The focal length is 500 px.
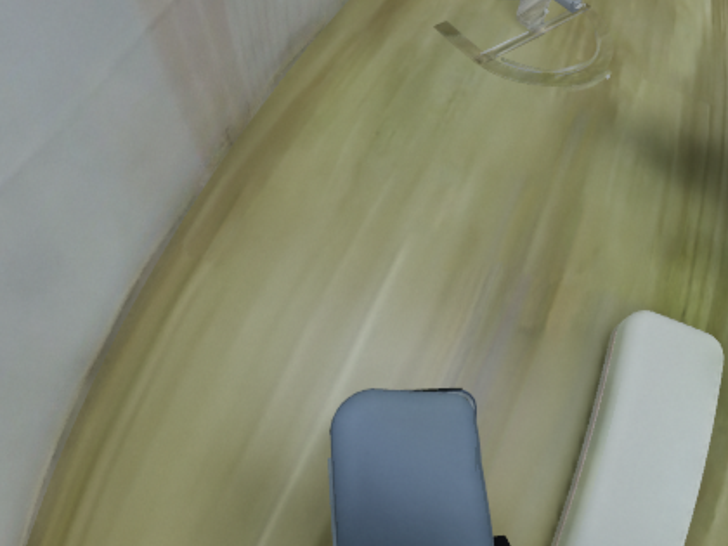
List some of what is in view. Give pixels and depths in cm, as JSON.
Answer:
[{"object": "cream glasses case", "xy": [650, 446], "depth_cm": 20.1}, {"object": "grey glasses case", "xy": [396, 538], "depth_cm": 14.9}]

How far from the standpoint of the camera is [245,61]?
0.297 meters

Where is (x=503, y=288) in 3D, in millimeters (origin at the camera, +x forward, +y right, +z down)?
(270, 78, 8)

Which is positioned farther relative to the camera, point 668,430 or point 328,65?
point 328,65

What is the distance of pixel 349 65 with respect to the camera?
338mm

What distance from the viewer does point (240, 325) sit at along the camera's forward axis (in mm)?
271

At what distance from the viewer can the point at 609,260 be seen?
273 mm

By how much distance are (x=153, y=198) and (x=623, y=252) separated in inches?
11.27

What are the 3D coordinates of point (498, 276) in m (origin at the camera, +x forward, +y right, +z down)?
(0.273, 0.076, 0.002)

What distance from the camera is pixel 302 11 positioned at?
0.328 meters

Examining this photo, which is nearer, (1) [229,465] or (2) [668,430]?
(2) [668,430]

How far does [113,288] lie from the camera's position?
0.934ft

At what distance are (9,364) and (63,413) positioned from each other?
7.4 cm

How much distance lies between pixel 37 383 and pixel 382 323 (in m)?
0.201

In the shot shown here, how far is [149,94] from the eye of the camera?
0.232 meters

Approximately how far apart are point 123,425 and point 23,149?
15.9cm

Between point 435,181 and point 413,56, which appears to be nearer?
point 435,181

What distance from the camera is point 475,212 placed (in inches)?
11.36
